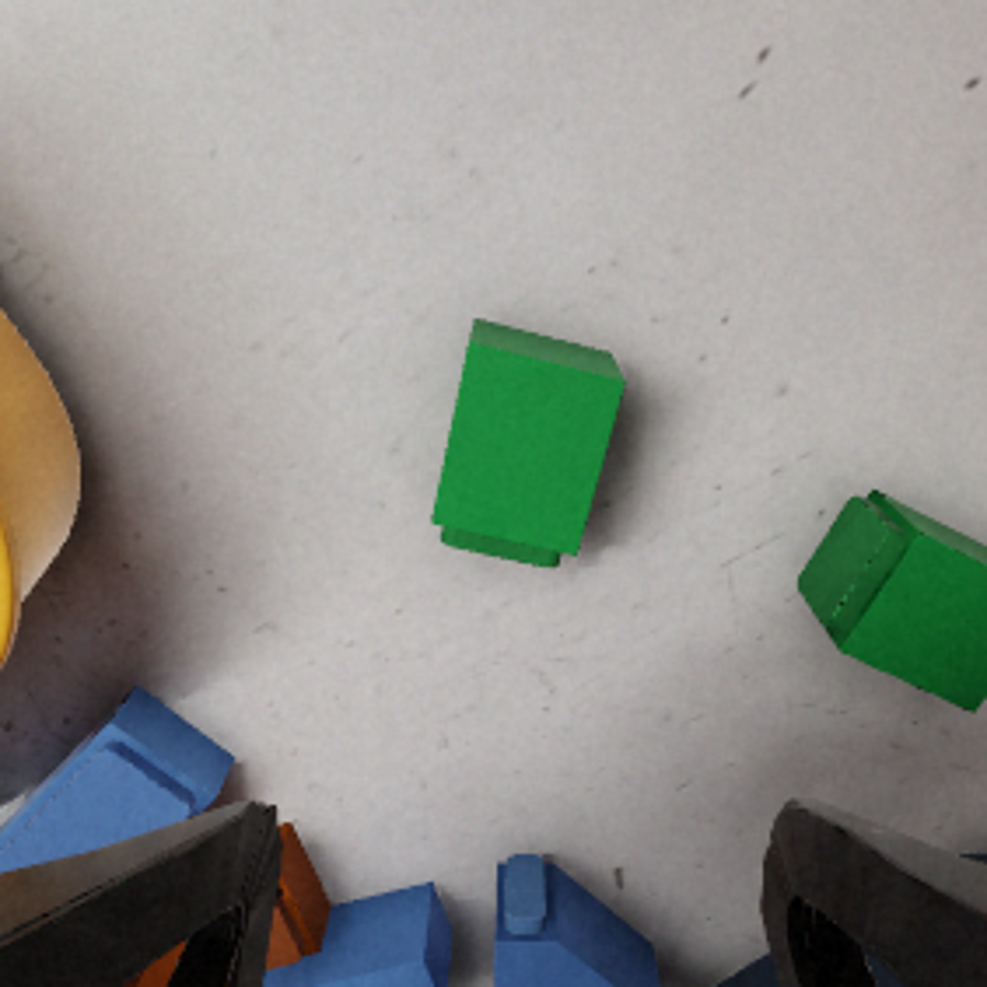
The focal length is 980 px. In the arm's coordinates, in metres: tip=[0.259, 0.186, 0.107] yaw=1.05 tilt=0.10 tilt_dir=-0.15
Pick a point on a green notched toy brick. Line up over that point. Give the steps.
Green notched toy brick: pixel (491, 505)
Spot straight below the gripper: (518, 556)
Error right in the image ~ -0.005 m
Error up in the image ~ 0.012 m
Image right, in the arm's axes = (cos(yaw), sin(yaw)) = (cos(1.05), sin(1.05)) = (0.498, 0.867)
Image up, in the arm's axes = (-sin(yaw), cos(yaw)) = (-0.867, 0.498)
Move = error right * image right + error up * image up = -0.005 * (0.498, 0.867) + 0.012 * (-0.867, 0.498) = (-0.013, 0.002) m
Goal = tip + move = (0.259, 0.186) + (-0.013, 0.002) = (0.246, 0.188) m
Length of the move = sqrt((-0.013)**2 + 0.002**2) = 0.013 m
Lined up before moving (within 0.02 m)? 0.013 < 0.02, so yes
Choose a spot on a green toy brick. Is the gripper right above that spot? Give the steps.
Green toy brick: pixel (897, 617)
Spot straight below the gripper: (518, 556)
Error right in the image ~ 0.085 m
Error up in the image ~ -0.015 m
Image right, in the arm's axes = (cos(yaw), sin(yaw)) = (cos(1.05), sin(1.05)) = (0.498, 0.867)
Image up, in the arm's axes = (-sin(yaw), cos(yaw)) = (-0.867, 0.498)
Move = error right * image right + error up * image up = 0.085 * (0.498, 0.867) + (-0.015) * (-0.867, 0.498) = (0.055, 0.066) m
Goal = tip + move = (0.259, 0.186) + (0.055, 0.066) = (0.314, 0.252) m
Length of the move = sqrt(0.055**2 + 0.066**2) = 0.086 m
Lined up (within 0.02 m)? 0.086 >= 0.02, so no
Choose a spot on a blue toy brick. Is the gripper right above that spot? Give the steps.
Blue toy brick: pixel (568, 953)
Spot straight below the gripper: (518, 556)
Error right in the image ~ 0.011 m
Error up in the image ~ -0.110 m
Image right, in the arm's axes = (cos(yaw), sin(yaw)) = (cos(1.05), sin(1.05)) = (0.498, 0.867)
Image up, in the arm's axes = (-sin(yaw), cos(yaw)) = (-0.867, 0.498)
Move = error right * image right + error up * image up = 0.011 * (0.498, 0.867) + (-0.110) * (-0.867, 0.498) = (0.101, -0.045) m
Goal = tip + move = (0.259, 0.186) + (0.101, -0.045) = (0.360, 0.141) m
Length of the move = sqrt(0.101**2 + (-0.045)**2) = 0.111 m
Lined up (within 0.02 m)? 0.111 >= 0.02, so no
